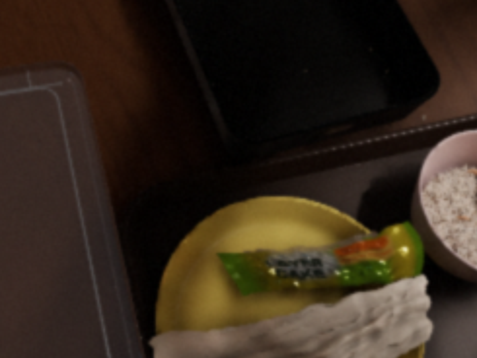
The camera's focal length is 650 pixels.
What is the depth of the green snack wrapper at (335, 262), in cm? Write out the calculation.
Physical size ~ 13.4 cm
Opposite edges: (233, 280), (422, 248)
Apparent size = sqrt((422 - 233)**2 + (280 - 248)**2) = 192 px
Depth = focal length * physical size / apparent size = 650 * 13.4 / 192 = 45.4 cm
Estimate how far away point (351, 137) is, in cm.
54.2
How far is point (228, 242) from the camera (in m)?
0.483
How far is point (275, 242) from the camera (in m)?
0.486
